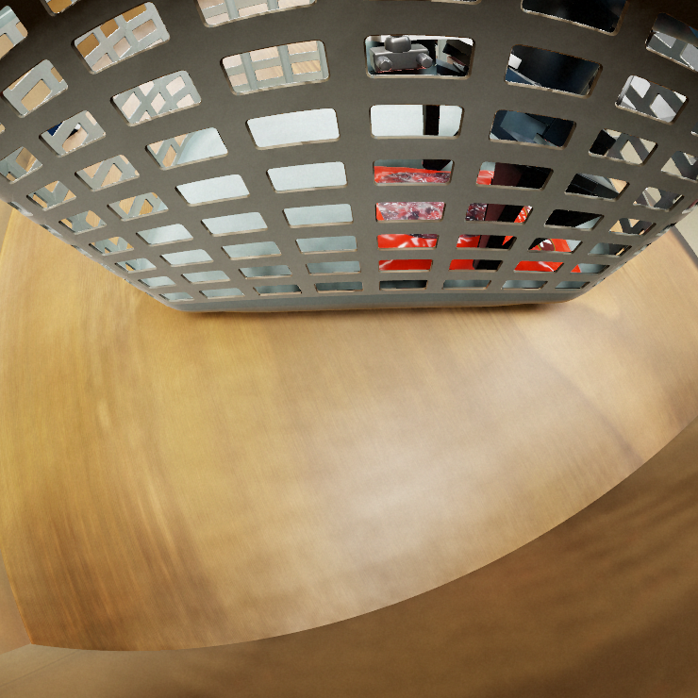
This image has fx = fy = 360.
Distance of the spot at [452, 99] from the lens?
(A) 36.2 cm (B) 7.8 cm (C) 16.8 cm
B
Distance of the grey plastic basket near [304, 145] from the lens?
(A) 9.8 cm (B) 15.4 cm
A
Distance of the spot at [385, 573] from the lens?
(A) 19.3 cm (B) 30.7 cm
A
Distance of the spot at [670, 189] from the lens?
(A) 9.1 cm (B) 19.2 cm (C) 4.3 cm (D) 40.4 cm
A
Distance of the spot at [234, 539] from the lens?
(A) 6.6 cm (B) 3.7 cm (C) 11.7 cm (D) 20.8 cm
D
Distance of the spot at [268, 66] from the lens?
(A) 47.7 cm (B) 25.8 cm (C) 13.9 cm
B
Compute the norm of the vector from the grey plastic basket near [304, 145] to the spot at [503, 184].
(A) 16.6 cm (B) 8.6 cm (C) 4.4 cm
B
